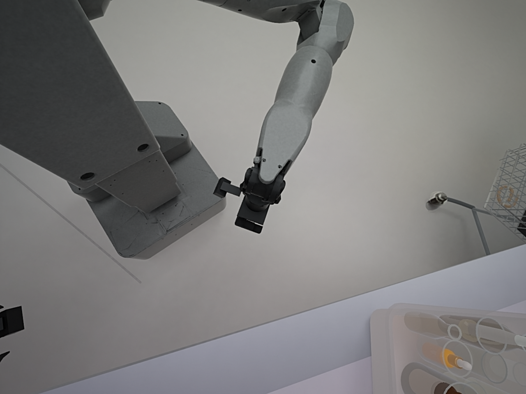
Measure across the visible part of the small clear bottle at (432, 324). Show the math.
Physical span ≈ 3.9 cm
Endpoints: (429, 337), (436, 315)
Apparent span = √((436 - 429)² + (337 - 315)²) = 23 px
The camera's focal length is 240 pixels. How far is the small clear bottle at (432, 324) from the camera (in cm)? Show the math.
Distance = focal length × physical span / apparent span = 240 × 3.9 / 23 = 40.7 cm
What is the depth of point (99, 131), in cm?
40.6
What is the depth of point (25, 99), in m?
0.30
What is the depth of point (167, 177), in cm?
81.3
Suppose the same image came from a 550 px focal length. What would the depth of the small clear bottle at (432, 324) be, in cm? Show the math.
Distance = focal length × physical span / apparent span = 550 × 3.9 / 23 = 93.3 cm
